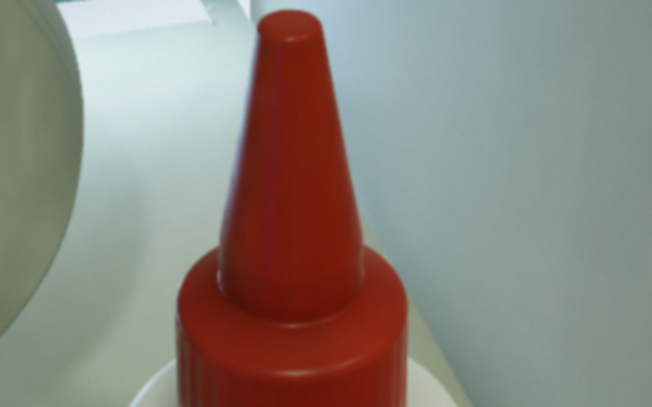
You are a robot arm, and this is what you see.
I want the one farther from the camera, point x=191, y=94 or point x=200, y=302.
point x=191, y=94
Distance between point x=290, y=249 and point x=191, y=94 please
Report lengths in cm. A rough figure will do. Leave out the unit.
42
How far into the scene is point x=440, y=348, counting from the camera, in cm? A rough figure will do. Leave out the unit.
38
